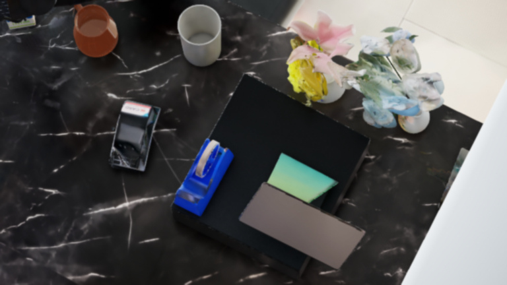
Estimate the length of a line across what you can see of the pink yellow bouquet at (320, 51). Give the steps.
Real span ≈ 21.9 cm
Opposite edges: (319, 10), (323, 102)
Span in pixels = sqrt((323 - 319)^2 + (102 - 10)^2) = 92 px
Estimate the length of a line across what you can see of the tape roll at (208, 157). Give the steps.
Real span ≈ 8.6 cm
Opposite edges: (198, 176), (216, 141)
Span in pixels = sqrt((216 - 198)^2 + (176 - 141)^2) = 39 px
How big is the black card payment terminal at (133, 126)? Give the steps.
Real span ≈ 15.9 cm
Opposite edges: (122, 170), (140, 102)
Span in pixels = sqrt((140 - 122)^2 + (170 - 102)^2) = 70 px
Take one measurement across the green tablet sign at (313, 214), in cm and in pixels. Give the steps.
Real span ≈ 24.0 cm
Opposite edges: (260, 186), (361, 239)
Span in pixels = sqrt((361 - 260)^2 + (239 - 186)^2) = 114 px
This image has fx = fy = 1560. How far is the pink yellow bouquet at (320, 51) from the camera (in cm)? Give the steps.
Distance from the camera = focal length * real span / span in pixels = 1560 * 21.9 / 92 = 371.3 cm
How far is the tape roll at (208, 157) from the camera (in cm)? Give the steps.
Distance from the camera = focal length * real span / span in pixels = 1560 * 8.6 / 39 = 344.0 cm
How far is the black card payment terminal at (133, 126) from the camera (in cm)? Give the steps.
Distance from the camera = focal length * real span / span in pixels = 1560 * 15.9 / 70 = 354.3 cm
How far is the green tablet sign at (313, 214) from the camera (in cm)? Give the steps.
Distance from the camera = focal length * real span / span in pixels = 1560 * 24.0 / 114 = 328.4 cm
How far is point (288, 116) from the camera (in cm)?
350.8
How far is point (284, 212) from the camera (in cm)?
330.0
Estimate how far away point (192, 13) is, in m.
3.567
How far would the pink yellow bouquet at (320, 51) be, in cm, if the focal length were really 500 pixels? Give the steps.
Distance from the camera = focal length * real span / span in pixels = 500 * 21.9 / 92 = 119.0 cm
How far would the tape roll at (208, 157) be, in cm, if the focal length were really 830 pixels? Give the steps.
Distance from the camera = focal length * real span / span in pixels = 830 * 8.6 / 39 = 183.0 cm
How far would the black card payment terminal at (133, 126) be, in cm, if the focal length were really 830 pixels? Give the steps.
Distance from the camera = focal length * real span / span in pixels = 830 * 15.9 / 70 = 188.5 cm
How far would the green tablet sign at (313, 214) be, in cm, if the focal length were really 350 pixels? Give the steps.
Distance from the camera = focal length * real span / span in pixels = 350 * 24.0 / 114 = 73.7 cm
